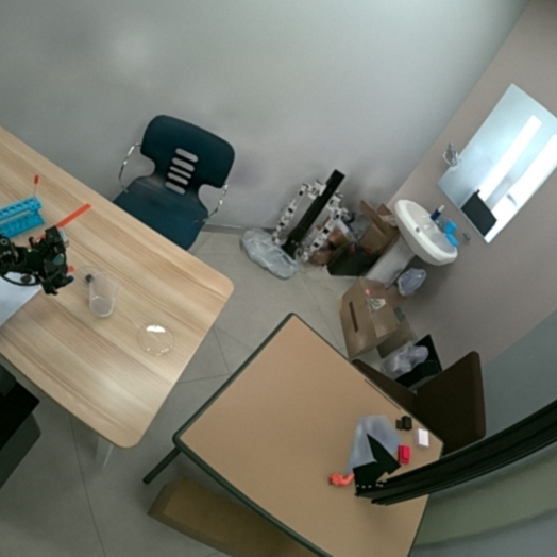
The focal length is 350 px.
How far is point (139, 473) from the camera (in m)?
1.176
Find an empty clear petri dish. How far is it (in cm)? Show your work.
Pixel: (149, 333)
Edges: (142, 325), (169, 352)
Size in pixels = √((169 − 142)² + (352 − 325)²) = 38 px
Actual size ≈ 9.5 cm
Distance from the camera = focal length × actual size / size in pixels = 350 × 9.5 / 38 = 87.5 cm
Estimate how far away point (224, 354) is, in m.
1.758
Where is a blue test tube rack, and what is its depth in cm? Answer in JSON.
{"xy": [20, 228], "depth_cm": 84.8}
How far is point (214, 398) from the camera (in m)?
0.770
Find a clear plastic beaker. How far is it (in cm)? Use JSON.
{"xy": [99, 283], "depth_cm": 80.6}
